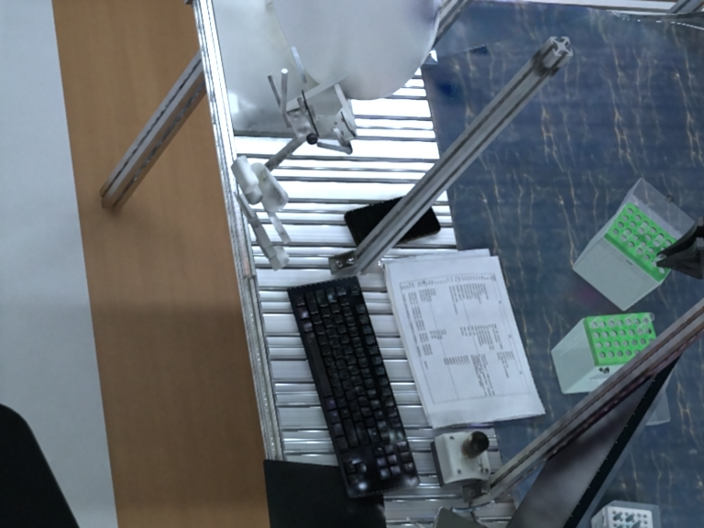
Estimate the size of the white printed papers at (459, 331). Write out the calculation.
True size ~ 30.0 cm
Edges: (435, 254), (488, 421)
Size in the image = sqrt((488 - 435)**2 + (421 - 254)**2) = 175 px
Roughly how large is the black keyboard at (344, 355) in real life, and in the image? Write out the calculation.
True size ~ 36.3 cm
Edges: (322, 281), (385, 492)
Size in the image = sqrt((385 - 322)**2 + (492 - 281)**2) = 220 px
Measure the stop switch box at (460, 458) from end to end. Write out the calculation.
True size ~ 8.7 cm
Edges: (433, 462), (487, 456)
Size in the image = sqrt((487 - 433)**2 + (462 - 456)**2) = 54 px
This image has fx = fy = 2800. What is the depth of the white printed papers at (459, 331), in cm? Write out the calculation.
Distance from the camera = focal length * true size / size in the image = 2800 * 30.0 / 175 = 480.0 cm
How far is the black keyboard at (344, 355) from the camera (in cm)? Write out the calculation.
Distance from the camera = focal length * true size / size in the image = 2800 * 36.3 / 220 = 462.0 cm
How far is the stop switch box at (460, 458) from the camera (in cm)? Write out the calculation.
Distance from the camera = focal length * true size / size in the image = 2800 * 8.7 / 54 = 451.1 cm
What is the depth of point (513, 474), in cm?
437.1
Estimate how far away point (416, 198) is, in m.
4.331
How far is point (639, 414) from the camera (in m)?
4.037
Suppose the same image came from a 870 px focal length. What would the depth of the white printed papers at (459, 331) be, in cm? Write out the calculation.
Distance from the camera = focal length * true size / size in the image = 870 * 30.0 / 175 = 149.1 cm
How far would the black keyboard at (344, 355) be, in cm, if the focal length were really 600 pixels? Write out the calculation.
Distance from the camera = focal length * true size / size in the image = 600 * 36.3 / 220 = 99.0 cm
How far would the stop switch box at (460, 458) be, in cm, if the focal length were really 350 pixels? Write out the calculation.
Distance from the camera = focal length * true size / size in the image = 350 * 8.7 / 54 = 56.4 cm
